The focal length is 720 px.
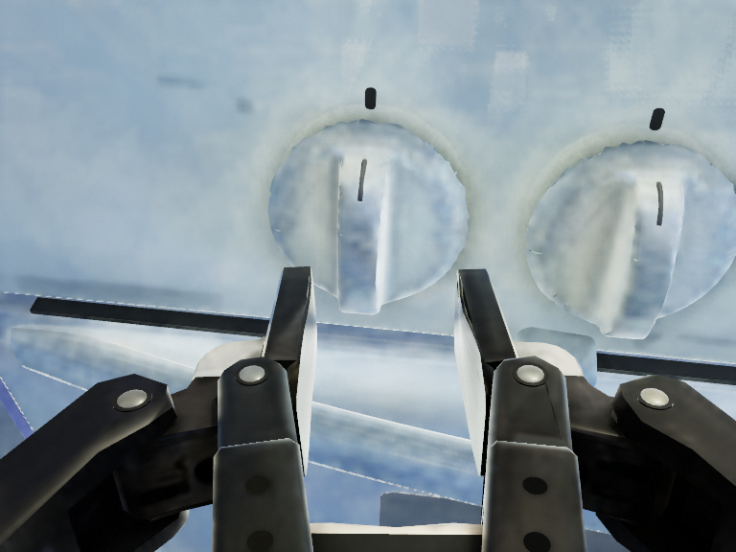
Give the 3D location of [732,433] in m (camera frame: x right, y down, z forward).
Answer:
(0.053, 0.023, 0.105)

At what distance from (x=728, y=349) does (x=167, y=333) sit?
0.637 ft

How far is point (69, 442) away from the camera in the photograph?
0.340ft

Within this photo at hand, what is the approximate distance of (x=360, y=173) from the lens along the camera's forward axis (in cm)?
18.1

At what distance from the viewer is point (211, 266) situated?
0.753ft

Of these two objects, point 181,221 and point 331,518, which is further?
point 331,518

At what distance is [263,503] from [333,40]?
0.427 feet

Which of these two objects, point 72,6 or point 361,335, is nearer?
point 72,6

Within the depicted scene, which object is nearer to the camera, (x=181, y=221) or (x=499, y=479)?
(x=499, y=479)

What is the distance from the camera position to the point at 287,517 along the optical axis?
0.282ft

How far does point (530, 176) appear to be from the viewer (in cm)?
19.9

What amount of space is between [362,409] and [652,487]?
0.19 m

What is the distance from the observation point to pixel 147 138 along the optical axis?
206mm

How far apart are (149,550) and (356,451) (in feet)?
0.44

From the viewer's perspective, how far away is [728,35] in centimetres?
17.1

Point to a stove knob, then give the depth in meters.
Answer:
(398, 218), 0.197 meters

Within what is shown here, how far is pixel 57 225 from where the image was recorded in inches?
8.95

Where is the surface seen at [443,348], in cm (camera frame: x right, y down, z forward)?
(2.8, 2.7, 26.3)
